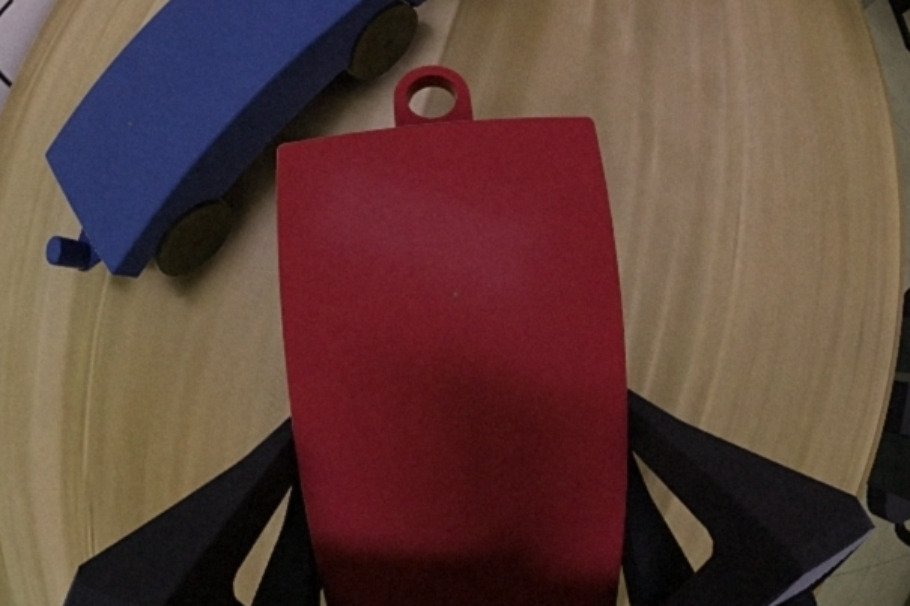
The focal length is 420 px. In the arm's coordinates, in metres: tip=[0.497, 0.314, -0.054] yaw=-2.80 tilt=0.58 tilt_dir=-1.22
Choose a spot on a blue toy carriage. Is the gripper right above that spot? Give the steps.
Blue toy carriage: at (254, 29)
Spot straight below the gripper: (455, 384)
Gap right in the image ≈ -0.054 m
Gap up in the image ≈ 0.119 m
Image right, in the arm's axes = (cos(yaw), sin(yaw)) = (cos(-2.80), sin(-2.80)) = (-0.942, -0.335)
Image up, in the arm's axes = (-sin(yaw), cos(yaw)) = (0.335, -0.942)
Move = gap right × image right + gap up × image up = -0.054 × (-0.942, -0.335) + 0.119 × (0.335, -0.942) = (0.091, -0.094) m
Target = tip + move = (0.497, 0.314) + (0.091, -0.094) = (0.588, 0.220) m
Distance to move = √(0.091² + (-0.094)²) = 0.131 m
Lined up (within 0.02 m)? 0.131 ≥ 0.02, so no
